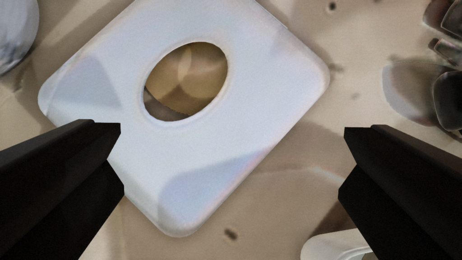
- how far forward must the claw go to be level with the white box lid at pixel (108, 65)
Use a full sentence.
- Measured along the approach axis, the fingertips are short of the white box lid at pixel (108, 65) by 96mm.
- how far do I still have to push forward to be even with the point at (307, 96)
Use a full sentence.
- The forward offset of the point at (307, 96) from the gripper's fingertips along the tool axis is 97mm.
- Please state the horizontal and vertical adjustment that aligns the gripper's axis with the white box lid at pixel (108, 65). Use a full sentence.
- The sideways and vertical offset from the gripper's axis to the white box lid at pixel (108, 65) is 68mm left and 20mm up.
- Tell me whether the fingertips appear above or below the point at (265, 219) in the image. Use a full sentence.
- The fingertips appear above the point at (265, 219) in the image.
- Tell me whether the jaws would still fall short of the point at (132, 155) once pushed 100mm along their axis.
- Nope.
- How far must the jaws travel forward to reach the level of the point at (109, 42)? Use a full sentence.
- The fingertips would draw level with the point at (109, 42) after a forward move of 104mm.
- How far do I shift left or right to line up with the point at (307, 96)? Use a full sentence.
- The off-center distance of the point at (307, 96) from the gripper centerline is 42mm right.
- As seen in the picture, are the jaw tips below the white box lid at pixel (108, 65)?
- Yep.
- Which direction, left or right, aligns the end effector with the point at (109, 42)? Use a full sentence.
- To grasp the point at (109, 42), the jaws have to slide left.
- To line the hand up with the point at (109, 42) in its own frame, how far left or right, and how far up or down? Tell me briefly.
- You'd move 70mm left and 33mm up.
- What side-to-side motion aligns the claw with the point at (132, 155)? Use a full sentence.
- Seen from the wrist camera, the point at (132, 155) is offset from the fingertips by 53mm left.
